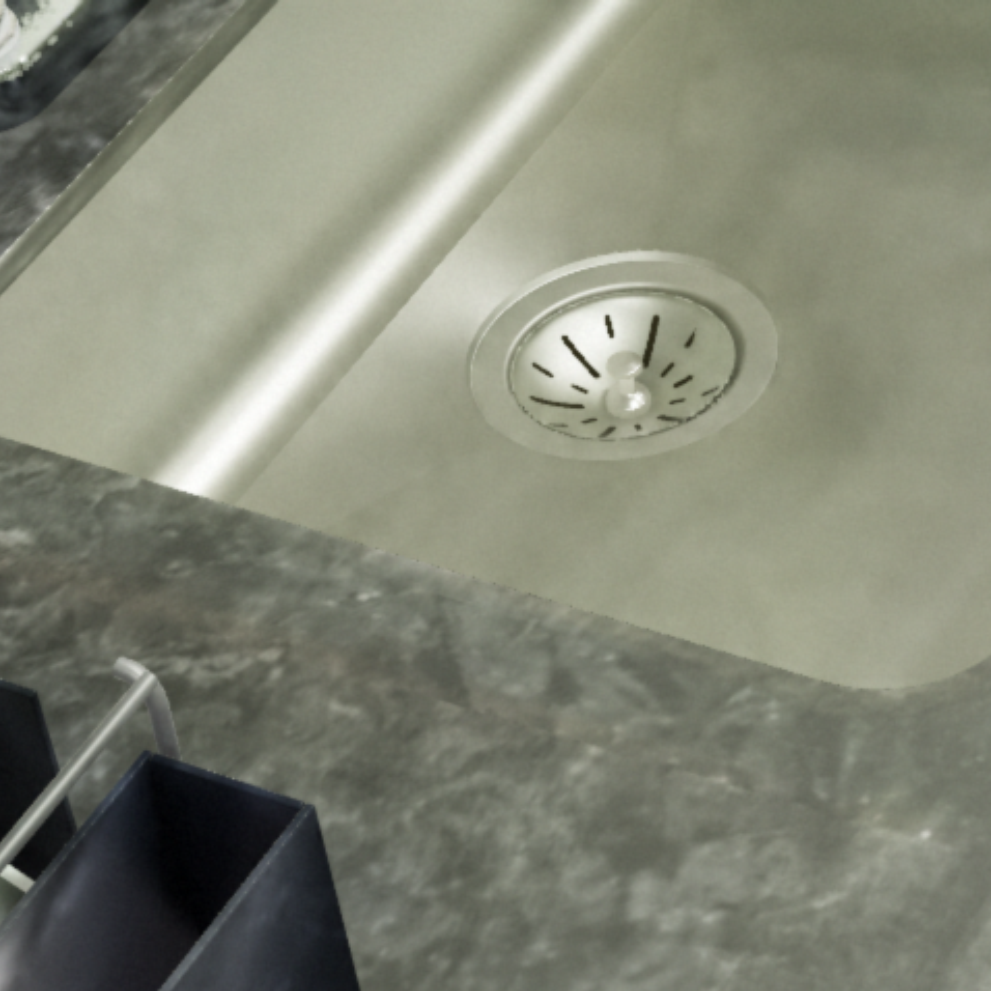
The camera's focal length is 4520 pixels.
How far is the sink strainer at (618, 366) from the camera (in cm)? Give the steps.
Actual span ≈ 8.4 cm
Edges: (512, 366), (735, 366)
Span in the image = 735 - 512 = 223 px
Distance = focal length · actual span / span in the image = 4520 · 8.4 / 223 = 170.3 cm
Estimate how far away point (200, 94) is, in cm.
161.2
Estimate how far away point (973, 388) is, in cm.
163.4
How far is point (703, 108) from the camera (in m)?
1.778
